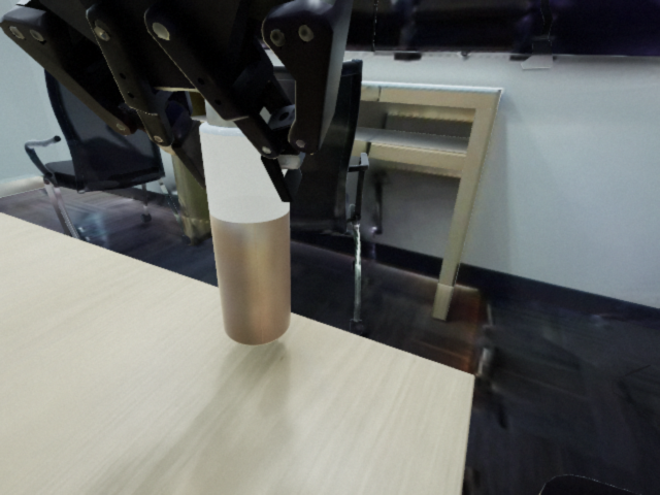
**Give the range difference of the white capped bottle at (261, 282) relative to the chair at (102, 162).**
Roughly -51.0 inches.

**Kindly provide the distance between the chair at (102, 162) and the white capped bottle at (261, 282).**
65.5 inches or so.

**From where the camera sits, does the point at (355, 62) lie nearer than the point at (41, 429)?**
No.

